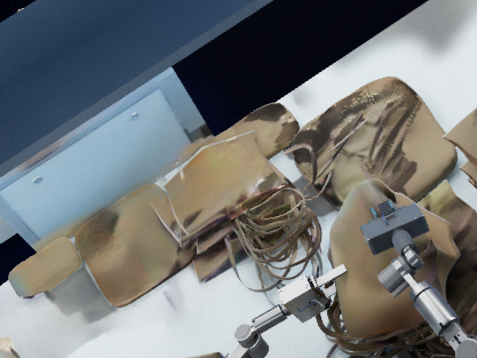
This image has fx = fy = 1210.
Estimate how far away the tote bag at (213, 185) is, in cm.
363.0
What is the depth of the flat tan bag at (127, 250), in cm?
354.6
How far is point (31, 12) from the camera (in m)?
2.104
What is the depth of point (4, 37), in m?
2.085
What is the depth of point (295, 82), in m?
4.806
